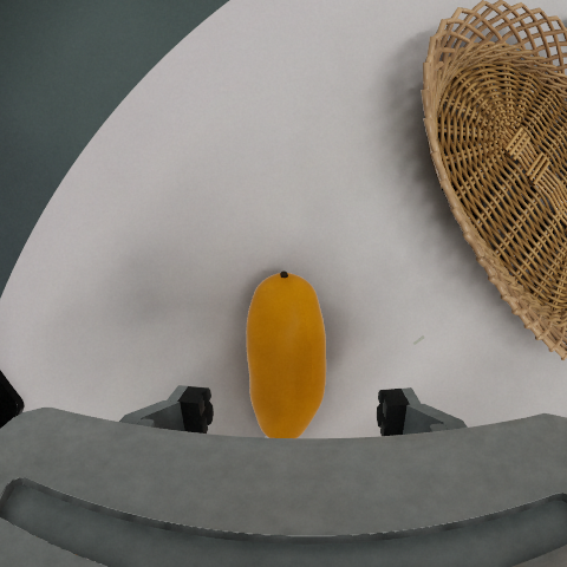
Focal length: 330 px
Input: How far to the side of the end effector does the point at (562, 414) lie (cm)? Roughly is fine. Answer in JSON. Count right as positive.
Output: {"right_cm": 28}
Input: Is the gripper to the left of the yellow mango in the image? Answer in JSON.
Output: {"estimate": false}
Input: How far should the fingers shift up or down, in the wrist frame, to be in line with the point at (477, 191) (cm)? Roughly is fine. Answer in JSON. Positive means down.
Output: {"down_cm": -11}
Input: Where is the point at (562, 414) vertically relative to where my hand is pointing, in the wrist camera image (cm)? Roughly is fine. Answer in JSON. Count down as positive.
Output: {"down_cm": 11}
